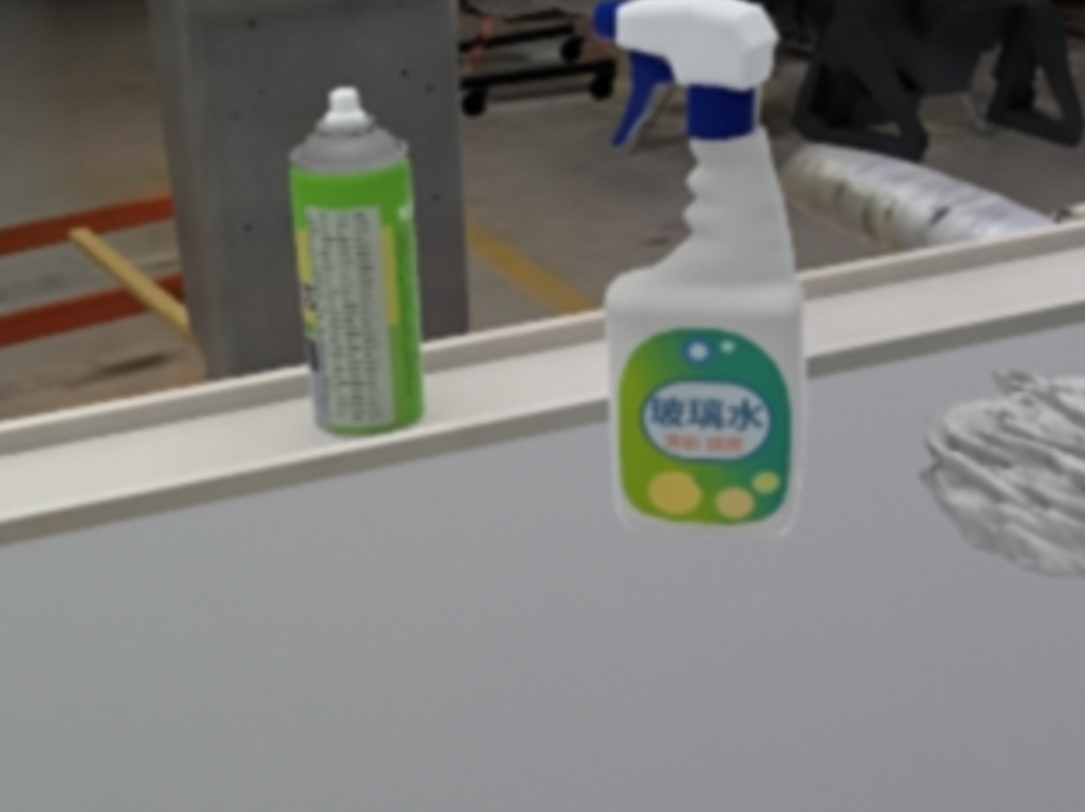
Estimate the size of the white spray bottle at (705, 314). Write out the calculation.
Physical span ≈ 19.0 cm
Edge pixels: (705, 140), (705, 538)
Span in pixels = 538 − 140 = 398 px
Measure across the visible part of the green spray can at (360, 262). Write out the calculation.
Physical span ≈ 6.4 cm
Edge pixels: (298, 269), (415, 257)
Span in pixels = √((415 − 298)² + (269 − 257)²) = 118 px
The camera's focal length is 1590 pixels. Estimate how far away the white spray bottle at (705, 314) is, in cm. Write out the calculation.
Depth = focal length × physical span ÷ span in pixels = 1590 × 19.0 ÷ 398 = 75.9 cm
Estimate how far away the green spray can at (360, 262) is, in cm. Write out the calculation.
Depth = focal length × physical span ÷ span in pixels = 1590 × 6.4 ÷ 118 = 86.2 cm
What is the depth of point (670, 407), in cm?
74.2
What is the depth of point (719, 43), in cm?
67.3
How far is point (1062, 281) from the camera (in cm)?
103.6
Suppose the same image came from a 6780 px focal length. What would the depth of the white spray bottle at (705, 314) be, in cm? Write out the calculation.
Depth = focal length × physical span ÷ span in pixels = 6780 × 19.0 ÷ 398 = 323.7 cm
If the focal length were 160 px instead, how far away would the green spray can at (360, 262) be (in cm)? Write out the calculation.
Depth = focal length × physical span ÷ span in pixels = 160 × 6.4 ÷ 118 = 8.7 cm
